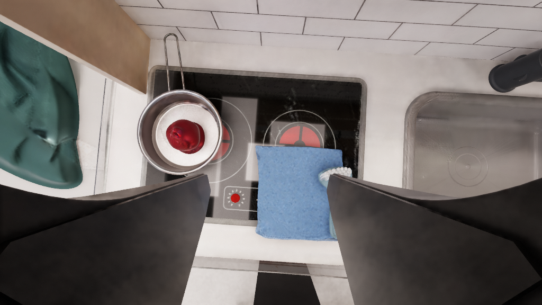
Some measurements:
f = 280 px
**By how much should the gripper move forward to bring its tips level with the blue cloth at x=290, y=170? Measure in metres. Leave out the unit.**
0.154

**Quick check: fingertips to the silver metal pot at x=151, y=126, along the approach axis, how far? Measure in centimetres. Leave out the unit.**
19.0

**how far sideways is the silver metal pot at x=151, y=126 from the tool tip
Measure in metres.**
left 0.147

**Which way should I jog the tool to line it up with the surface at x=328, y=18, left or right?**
right

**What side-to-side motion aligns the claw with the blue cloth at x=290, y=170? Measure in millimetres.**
right 26

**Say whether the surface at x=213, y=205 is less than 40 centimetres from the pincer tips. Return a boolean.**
true

